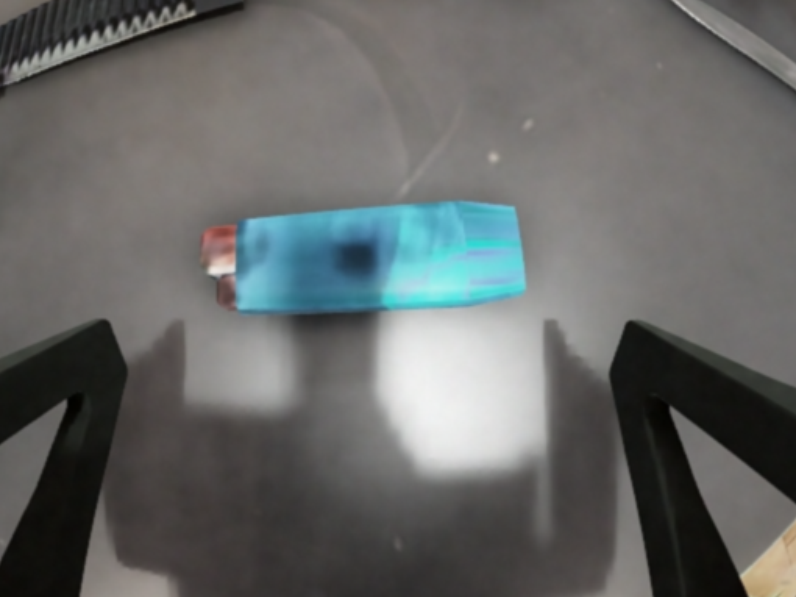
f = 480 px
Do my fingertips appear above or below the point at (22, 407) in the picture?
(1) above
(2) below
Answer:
1
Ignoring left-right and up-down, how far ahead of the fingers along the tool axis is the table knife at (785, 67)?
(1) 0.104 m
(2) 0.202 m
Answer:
1
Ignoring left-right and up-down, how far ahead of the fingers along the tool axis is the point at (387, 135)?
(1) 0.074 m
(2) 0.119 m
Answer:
1
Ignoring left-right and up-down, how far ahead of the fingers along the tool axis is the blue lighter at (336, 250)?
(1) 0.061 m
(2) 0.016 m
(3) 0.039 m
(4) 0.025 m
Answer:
3
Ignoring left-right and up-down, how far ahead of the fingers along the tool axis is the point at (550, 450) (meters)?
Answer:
0.013 m
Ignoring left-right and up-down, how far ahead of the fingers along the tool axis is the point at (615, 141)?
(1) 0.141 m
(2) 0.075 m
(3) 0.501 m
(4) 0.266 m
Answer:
2
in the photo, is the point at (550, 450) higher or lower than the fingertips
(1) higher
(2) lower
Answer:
2
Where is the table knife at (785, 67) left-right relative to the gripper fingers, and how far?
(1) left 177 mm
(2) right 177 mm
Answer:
2
